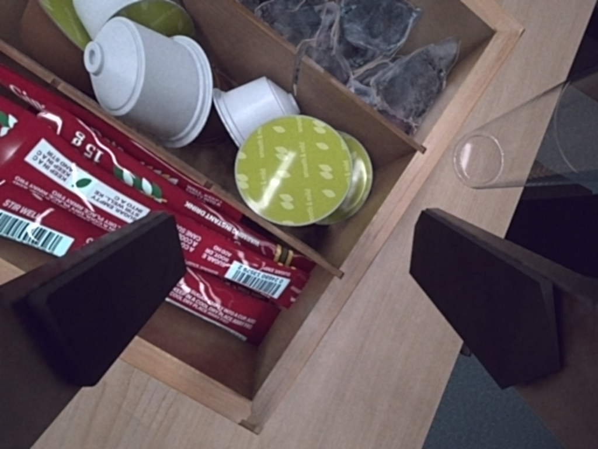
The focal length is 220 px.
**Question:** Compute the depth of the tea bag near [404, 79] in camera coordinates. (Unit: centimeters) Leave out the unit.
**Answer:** 11.5

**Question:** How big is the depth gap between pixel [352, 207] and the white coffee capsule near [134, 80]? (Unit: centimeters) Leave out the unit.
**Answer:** 4.0

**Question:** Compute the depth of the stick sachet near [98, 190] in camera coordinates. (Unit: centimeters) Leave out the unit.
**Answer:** 9.7

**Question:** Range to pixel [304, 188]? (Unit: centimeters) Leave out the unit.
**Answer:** 10.0

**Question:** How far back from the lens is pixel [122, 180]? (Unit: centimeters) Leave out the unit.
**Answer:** 10.5

